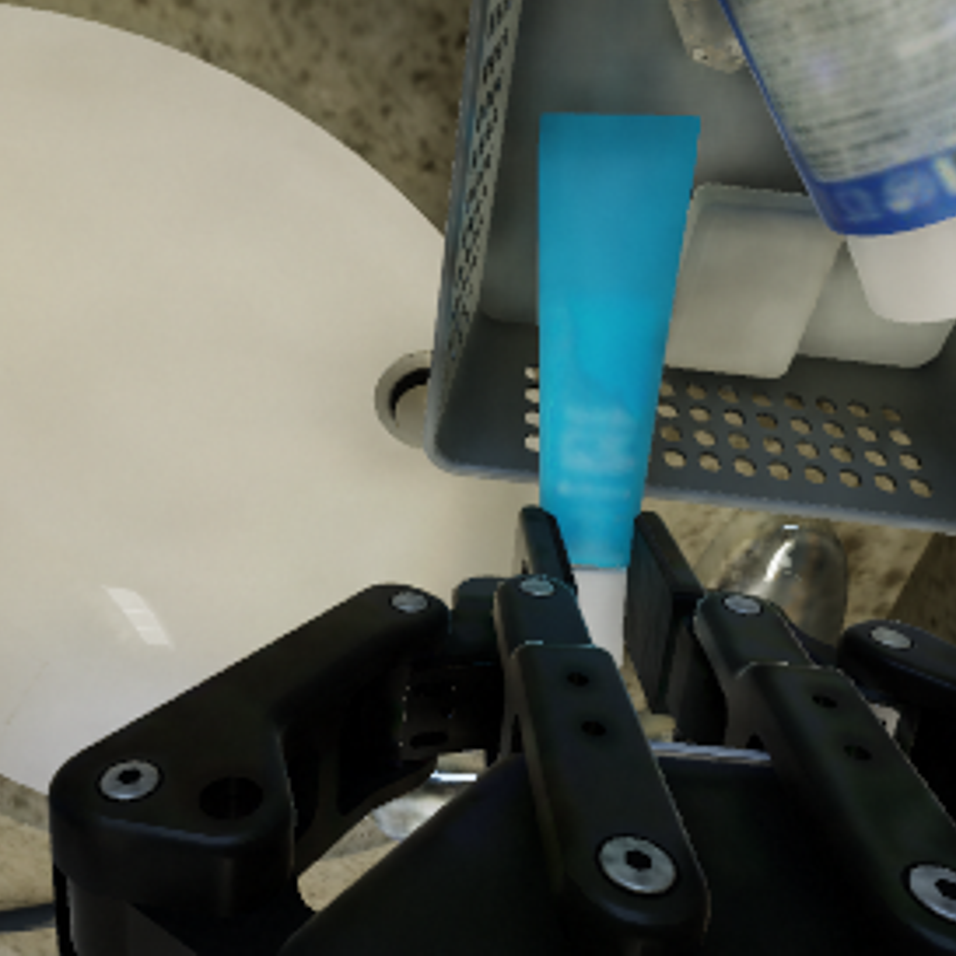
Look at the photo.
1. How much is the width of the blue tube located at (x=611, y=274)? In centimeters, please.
approximately 2.4 cm
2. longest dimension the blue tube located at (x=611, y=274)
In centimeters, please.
approximately 8.5 cm
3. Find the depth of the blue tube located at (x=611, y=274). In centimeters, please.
approximately 16.3 cm
